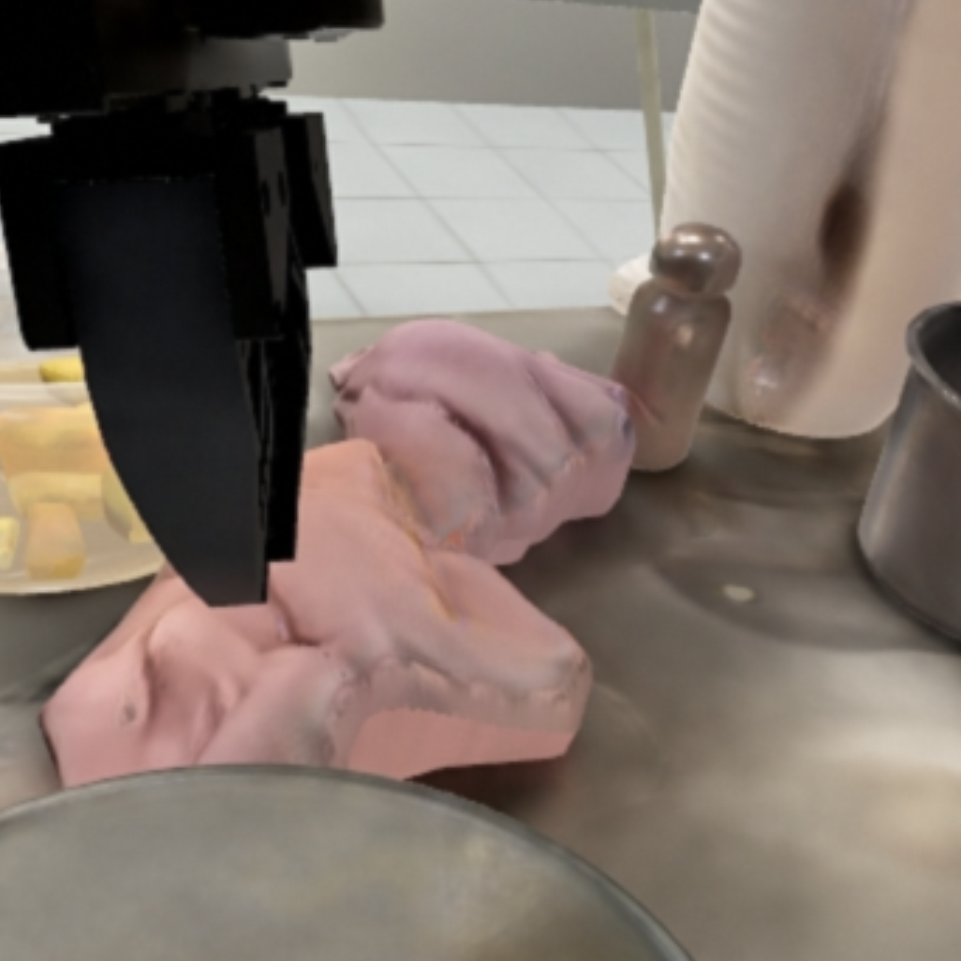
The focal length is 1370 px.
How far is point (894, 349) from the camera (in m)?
0.557
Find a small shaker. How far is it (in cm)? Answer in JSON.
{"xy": [656, 330], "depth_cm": 50.5}
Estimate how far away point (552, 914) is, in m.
0.282
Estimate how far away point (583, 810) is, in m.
0.382
